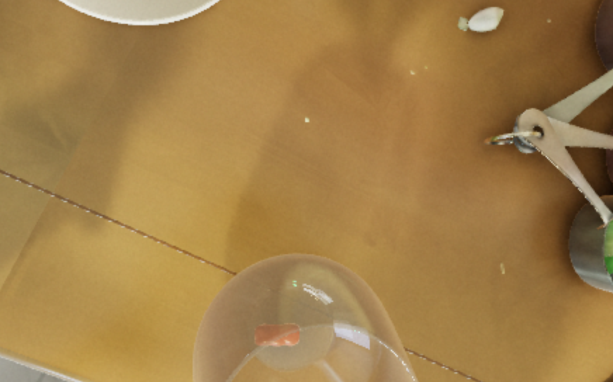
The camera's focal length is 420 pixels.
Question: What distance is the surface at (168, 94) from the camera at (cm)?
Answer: 22.9 cm

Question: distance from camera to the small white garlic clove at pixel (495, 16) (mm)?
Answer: 252 mm

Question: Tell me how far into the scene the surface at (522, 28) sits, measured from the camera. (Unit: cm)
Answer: 25.8 cm

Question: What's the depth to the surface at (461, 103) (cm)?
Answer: 25.1 cm

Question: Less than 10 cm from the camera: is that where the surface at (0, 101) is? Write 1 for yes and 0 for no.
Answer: 0

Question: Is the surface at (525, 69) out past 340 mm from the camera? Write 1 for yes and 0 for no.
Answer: 0

